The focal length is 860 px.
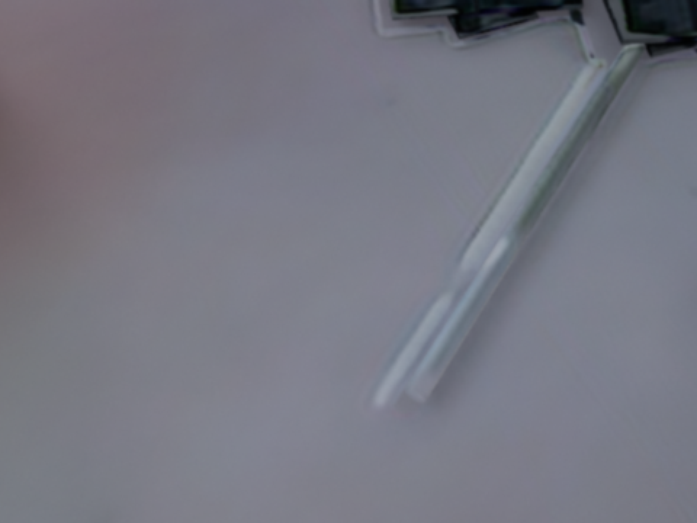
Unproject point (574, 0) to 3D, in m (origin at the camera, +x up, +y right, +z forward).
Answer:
(0.058, 0.050, 0.190)

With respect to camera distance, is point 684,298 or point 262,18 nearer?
point 684,298

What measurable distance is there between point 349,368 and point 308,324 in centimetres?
1.2

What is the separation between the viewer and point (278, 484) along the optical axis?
147mm

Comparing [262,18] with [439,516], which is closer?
[439,516]

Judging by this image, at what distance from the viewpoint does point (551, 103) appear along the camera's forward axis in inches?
7.18

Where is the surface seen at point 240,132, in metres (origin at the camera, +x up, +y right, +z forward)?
(0.027, -0.023, 0.181)

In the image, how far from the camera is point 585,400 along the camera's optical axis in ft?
0.50

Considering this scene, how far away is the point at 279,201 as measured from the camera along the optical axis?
0.17 meters

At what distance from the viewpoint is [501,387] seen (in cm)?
15.4

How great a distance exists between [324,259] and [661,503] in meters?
0.07

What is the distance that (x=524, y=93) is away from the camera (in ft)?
0.60

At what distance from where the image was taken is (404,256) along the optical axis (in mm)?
166

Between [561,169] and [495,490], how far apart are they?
2.53 inches

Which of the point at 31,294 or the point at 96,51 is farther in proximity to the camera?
the point at 96,51

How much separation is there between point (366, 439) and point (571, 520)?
37 millimetres

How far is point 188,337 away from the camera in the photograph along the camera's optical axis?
160 millimetres
